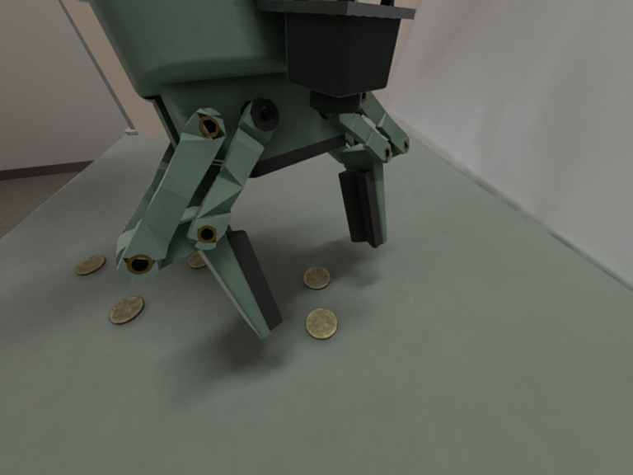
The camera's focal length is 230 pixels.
**Question:** Which is nearest the camera out of the spot at pixel (603, 425) and the spot at pixel (278, 195)?
**Answer:** the spot at pixel (603, 425)

**Question:** Which is nearest the camera out of the spot at pixel (222, 354) and the spot at pixel (175, 463)?
**Answer:** the spot at pixel (175, 463)

**Question:** Which is nearest the camera out of the spot at pixel (104, 339) and the spot at pixel (133, 391)?
**Answer:** the spot at pixel (133, 391)

